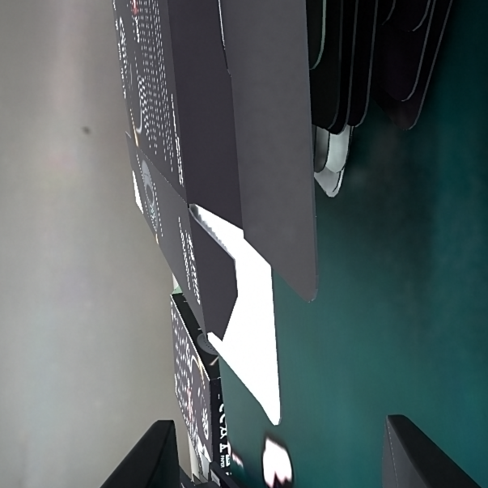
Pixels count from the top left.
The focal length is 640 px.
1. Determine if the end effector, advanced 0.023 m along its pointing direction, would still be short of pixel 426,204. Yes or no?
yes
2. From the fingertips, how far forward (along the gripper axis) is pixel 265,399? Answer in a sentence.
The along-axis distance from the fingertips to pixel 265,399 works out to 0.029 m.
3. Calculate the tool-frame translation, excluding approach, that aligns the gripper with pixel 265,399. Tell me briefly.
You'd move 0.002 m left and 0.015 m down.
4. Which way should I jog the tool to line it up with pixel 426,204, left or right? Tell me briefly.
To center on pixel 426,204, the arm must translate right.
